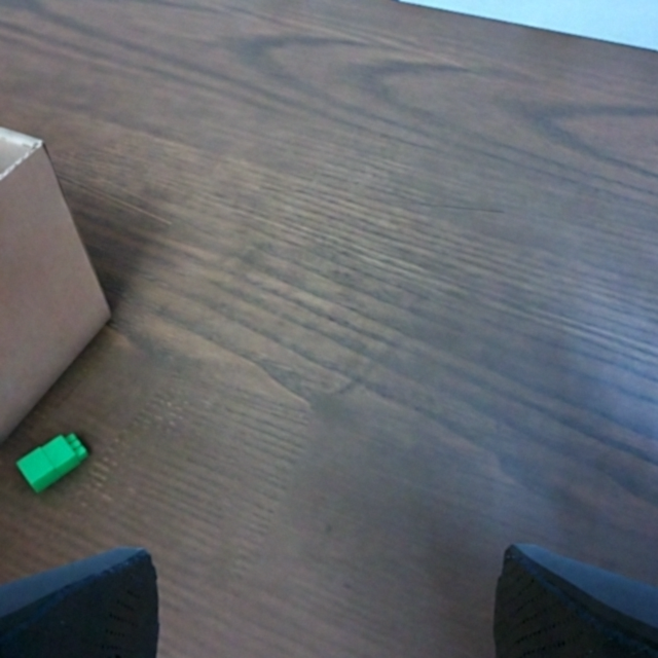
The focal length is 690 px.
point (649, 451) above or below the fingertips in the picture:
Above.
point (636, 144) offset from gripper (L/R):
Right by 183 mm.
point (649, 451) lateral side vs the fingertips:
Right.
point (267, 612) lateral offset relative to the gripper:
Left by 21 mm.
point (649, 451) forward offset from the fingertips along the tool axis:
191 mm.
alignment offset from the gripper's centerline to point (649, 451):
Right by 132 mm and down by 60 mm.
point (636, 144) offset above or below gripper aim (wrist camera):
Up by 69 mm.
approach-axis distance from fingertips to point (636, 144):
348 mm.
